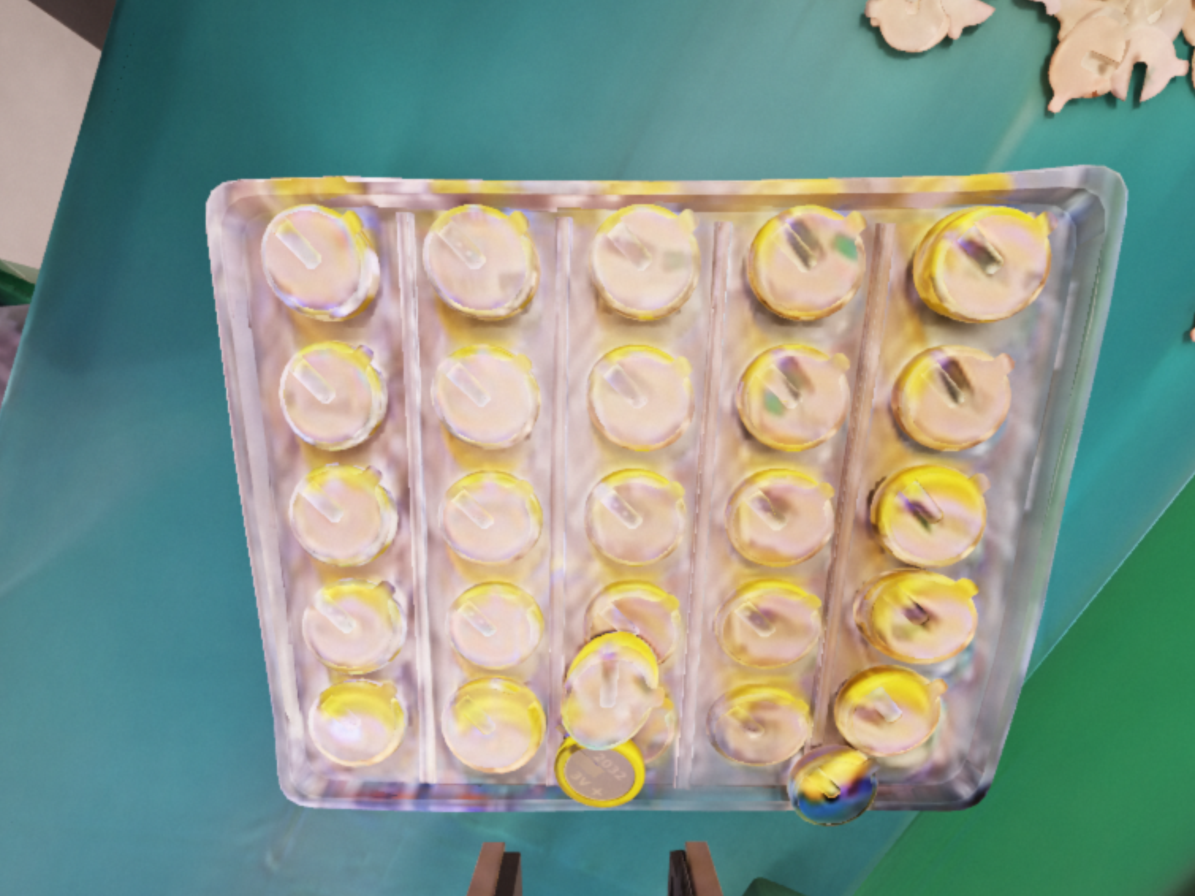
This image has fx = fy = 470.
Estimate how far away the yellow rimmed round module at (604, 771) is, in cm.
10.8
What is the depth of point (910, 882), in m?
0.202
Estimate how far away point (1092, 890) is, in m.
0.203
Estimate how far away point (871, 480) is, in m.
0.101
